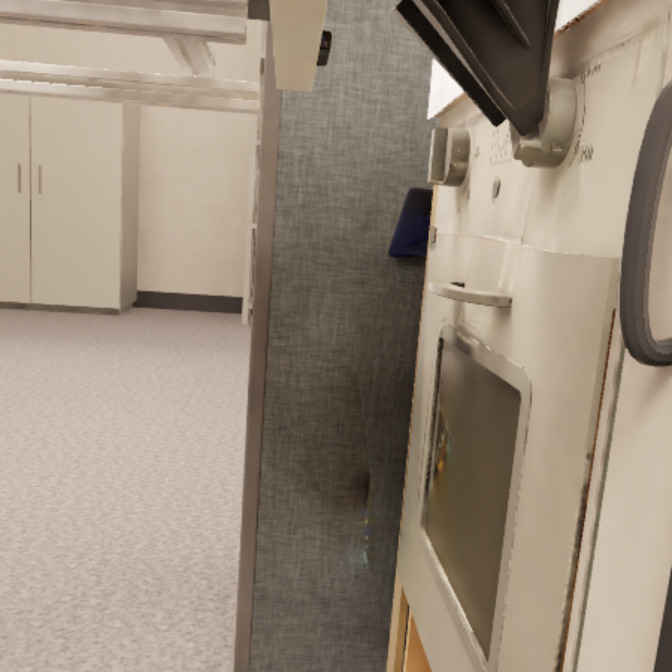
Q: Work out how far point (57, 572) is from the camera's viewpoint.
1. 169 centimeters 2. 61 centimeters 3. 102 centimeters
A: 3.
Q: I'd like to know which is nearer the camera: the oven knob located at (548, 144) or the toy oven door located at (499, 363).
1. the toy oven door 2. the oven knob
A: 2.
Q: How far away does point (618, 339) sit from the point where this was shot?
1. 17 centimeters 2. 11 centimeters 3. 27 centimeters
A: 3.
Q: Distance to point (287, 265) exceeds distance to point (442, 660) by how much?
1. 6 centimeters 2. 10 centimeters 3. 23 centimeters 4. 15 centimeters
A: 3.
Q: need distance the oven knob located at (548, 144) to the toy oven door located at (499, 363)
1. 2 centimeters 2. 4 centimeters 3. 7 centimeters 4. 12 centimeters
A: 4.
